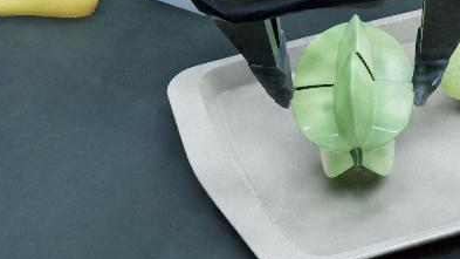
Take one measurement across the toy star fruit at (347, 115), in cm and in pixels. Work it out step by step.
Actual span ~ 4.5 cm
Opposite edges: (326, 174), (365, 67)
Span in the image = sqrt((365 - 326)**2 + (174 - 67)**2) = 114 px
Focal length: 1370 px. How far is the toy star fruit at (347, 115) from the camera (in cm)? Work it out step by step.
Depth = focal length * actual span / span in the image = 1370 * 4.5 / 114 = 54.1 cm
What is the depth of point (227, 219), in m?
0.520
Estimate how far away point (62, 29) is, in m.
0.670
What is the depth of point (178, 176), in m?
0.564
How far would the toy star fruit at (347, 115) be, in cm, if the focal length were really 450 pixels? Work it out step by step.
Depth = focal length * actual span / span in the image = 450 * 4.5 / 114 = 17.8 cm
